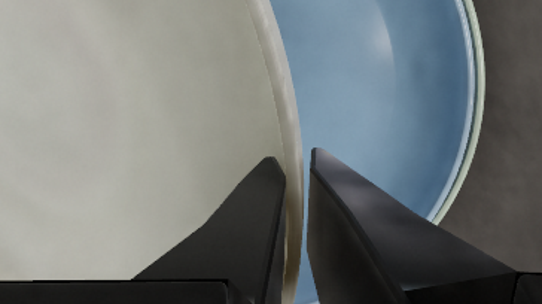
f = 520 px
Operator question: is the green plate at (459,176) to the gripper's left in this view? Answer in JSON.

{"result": false}

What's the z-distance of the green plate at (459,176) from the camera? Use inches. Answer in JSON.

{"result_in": 7.4}

